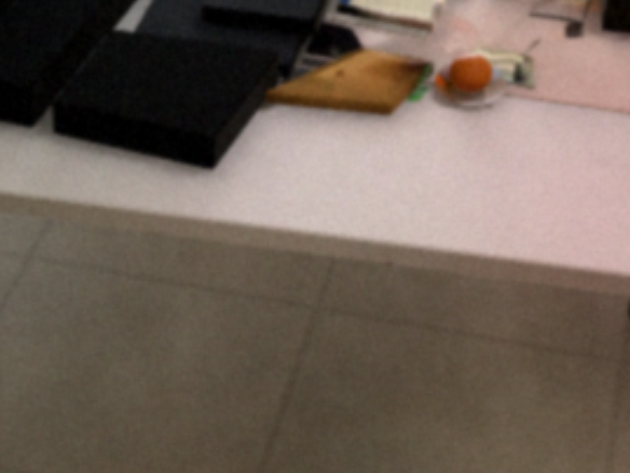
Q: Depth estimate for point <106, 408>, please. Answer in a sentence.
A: Point <106, 408> has a depth from the camera of 7.8 feet.
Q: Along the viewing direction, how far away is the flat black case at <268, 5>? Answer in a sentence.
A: The flat black case at <268, 5> is at a depth of 5.7 feet.
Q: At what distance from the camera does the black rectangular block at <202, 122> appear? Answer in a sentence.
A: As far as I can tell, the black rectangular block at <202, 122> is 5.2 feet from the camera.
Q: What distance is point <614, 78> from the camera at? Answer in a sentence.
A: The picture puts point <614, 78> at a depth of 5.6 feet.
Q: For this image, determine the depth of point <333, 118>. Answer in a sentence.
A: The camera sees point <333, 118> at a depth of 5.4 feet.
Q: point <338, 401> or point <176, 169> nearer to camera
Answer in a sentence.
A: Weighing point <338, 401> against point <176, 169> for camera distance, the nearer is point <176, 169>.
